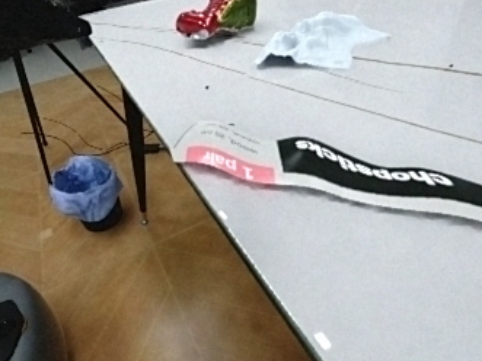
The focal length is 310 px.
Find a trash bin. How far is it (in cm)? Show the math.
Location: (76, 188)
Edges: (86, 155), (86, 229)
Apparent size = 229 - 155 = 74 px
Physical size: about 29.5 cm
Distance from the camera = focal length * physical size / apparent size = 310 * 29.5 / 74 = 123.6 cm
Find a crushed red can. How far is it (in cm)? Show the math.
Location: (230, 0)
Edges: (176, 22), (257, 2)
Apparent size = sqrt((257 - 176)^2 + (22 - 2)^2) = 83 px
Physical size: about 12.0 cm
Distance from the camera = focal length * physical size / apparent size = 310 * 12.0 / 83 = 44.8 cm
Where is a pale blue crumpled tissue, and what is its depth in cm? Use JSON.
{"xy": [319, 32], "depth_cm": 34.0}
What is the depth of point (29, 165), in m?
1.705
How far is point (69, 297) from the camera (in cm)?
100.2
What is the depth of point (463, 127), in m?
0.194
